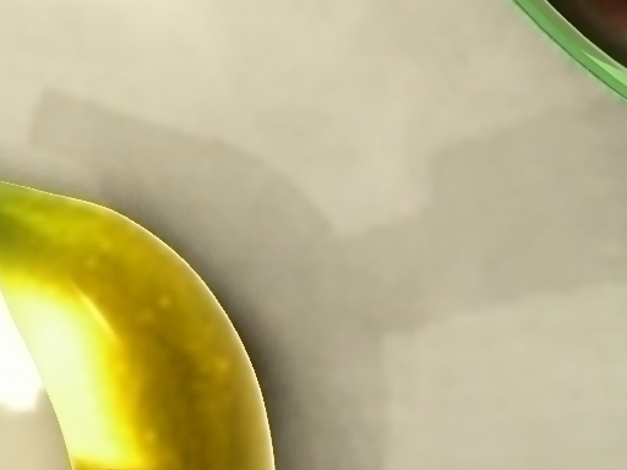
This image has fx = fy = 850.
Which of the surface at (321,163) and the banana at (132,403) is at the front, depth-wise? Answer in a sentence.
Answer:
Measured from the camera, the closer of the surface at (321,163) and the banana at (132,403) is the banana at (132,403).
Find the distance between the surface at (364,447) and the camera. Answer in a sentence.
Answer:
Looking through the camera, the surface at (364,447) is about 0.189 m away.
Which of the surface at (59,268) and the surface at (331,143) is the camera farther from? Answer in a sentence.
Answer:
Checking the surface at (59,268) against the surface at (331,143), the farther from the camera turns out to be the surface at (331,143).
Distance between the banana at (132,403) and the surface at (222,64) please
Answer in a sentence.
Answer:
The estimated distance from the surface at (222,64) to the banana at (132,403) is 0.065 m.
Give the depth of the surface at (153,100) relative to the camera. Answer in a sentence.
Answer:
Along the camera's viewing axis, the surface at (153,100) is 0.163 m out.
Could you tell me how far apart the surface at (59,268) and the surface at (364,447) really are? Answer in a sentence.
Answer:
From the surface at (59,268) to the surface at (364,447) it is 0.084 m.
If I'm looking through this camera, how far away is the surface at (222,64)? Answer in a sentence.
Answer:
Measured from the camera, the surface at (222,64) is 0.161 m away.
